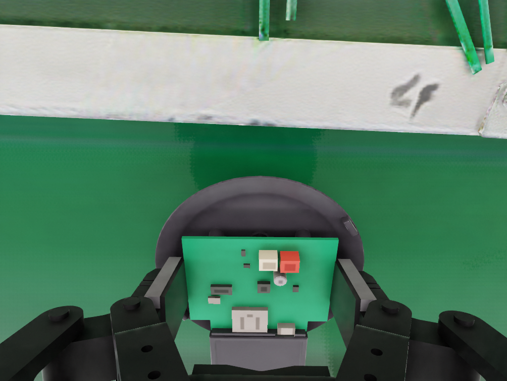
1. Sideways move to line up with the green plastic strip at (460, 25), please. Answer in a sentence.
The off-center distance of the green plastic strip at (460, 25) from the gripper centerline is 8.6 centimeters right.
2. by how far is the green plastic strip at (460, 25) above or below the gripper axis in the wrist cam image
Answer in a sentence.
In the tool frame, the green plastic strip at (460, 25)'s up/down displacement from the approach line is 10.5 centimeters up.
3. how far is the green plastic strip at (460, 25) in front of gripper along the direction its pointing
Answer in a sentence.
Depth-wise, along the approach, the green plastic strip at (460, 25) lies in front of the fingers by 2.6 centimeters.
